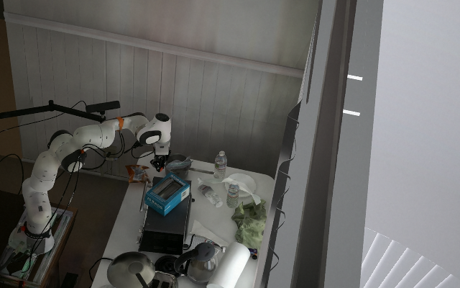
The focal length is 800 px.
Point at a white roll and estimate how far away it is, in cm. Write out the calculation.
Location: (223, 276)
Edge pixels: (218, 262), (240, 274)
Size in the image = √((240 - 218)² + (274 - 262)²) = 25 px
Real size ≈ 12.5 cm
Depth = focal length × real size / size in the image = 800 × 12.5 / 25 = 400.0 cm
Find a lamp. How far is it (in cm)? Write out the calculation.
Location: (127, 267)
Edge pixels: (107, 269), (155, 269)
Size in the image = 155 - 107 = 48 px
Real size ≈ 19.7 cm
Depth = focal length × real size / size in the image = 800 × 19.7 / 48 = 328.3 cm
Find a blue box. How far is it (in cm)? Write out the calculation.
Location: (169, 191)
Edge pixels: (151, 207), (183, 180)
Size in the image = √((183 - 151)² + (207 - 180)²) = 42 px
Real size ≈ 21.3 cm
Depth = focal length × real size / size in the image = 800 × 21.3 / 42 = 405.7 cm
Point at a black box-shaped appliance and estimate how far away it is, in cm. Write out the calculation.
Location: (154, 229)
Edge pixels: (145, 213), (189, 218)
Size in the image = √((189 - 145)² + (218 - 213)²) = 44 px
Real size ≈ 22.9 cm
Depth = focal length × real size / size in the image = 800 × 22.9 / 44 = 416.4 cm
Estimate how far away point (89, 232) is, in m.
5.07
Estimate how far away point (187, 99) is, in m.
4.83
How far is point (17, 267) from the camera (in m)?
3.99
